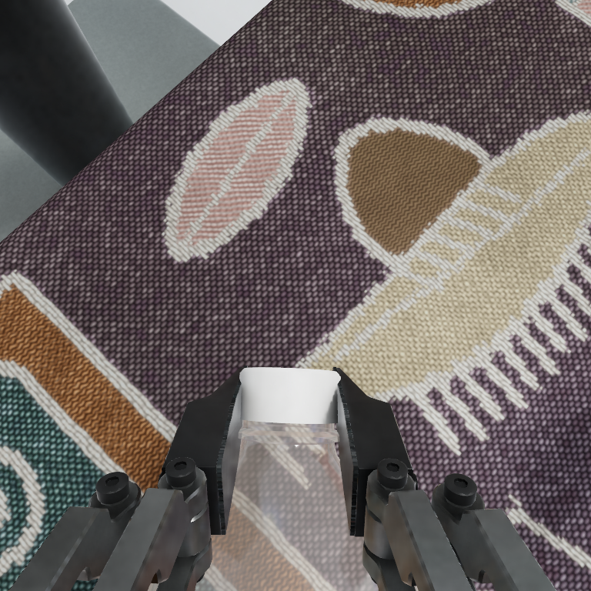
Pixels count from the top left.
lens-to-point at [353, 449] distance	10.8 centimeters
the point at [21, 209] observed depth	68.8 centimeters
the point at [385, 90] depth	25.0 centimeters
